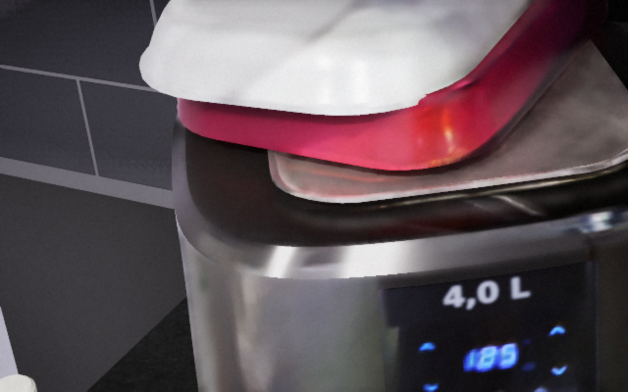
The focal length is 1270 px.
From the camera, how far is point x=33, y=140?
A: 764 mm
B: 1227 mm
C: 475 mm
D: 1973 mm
B

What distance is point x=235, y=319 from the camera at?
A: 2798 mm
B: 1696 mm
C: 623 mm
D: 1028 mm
C

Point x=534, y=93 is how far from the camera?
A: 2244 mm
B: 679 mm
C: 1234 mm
B

